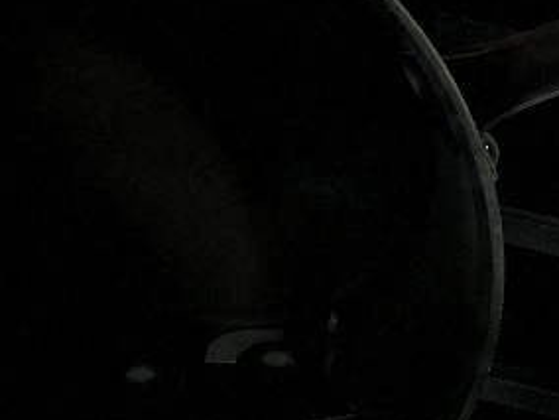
**How far back from the lens is the surface at <304, 273>? Report lengths in cm.**
Along the camera's viewing axis, the surface at <304, 273> is 15.4 centimetres out.

**So how far away from us is the surface at <105, 139> in this picture? Report lengths in cm.**
The camera's distance to the surface at <105, 139> comes out to 29.9 centimetres.

**For this image, determine the depth of the surface at <182, 259>. Report lengths in cm.**
Measured from the camera, the surface at <182, 259> is 30.8 centimetres away.

**Estimate the camera's range to the surface at <36, 373>. Report lengths in cm.**
The surface at <36, 373> appears at a camera distance of 26.4 centimetres.

**Where along the depth axis is the surface at <95, 267>, counting from the camera? Report lengths in cm.**
The z-distance from the camera to the surface at <95, 267> is 31.2 centimetres.

**Give the depth of the surface at <304, 219> relative to the camera. Report lengths in cm.**
The range from the camera to the surface at <304, 219> is 29.6 centimetres.

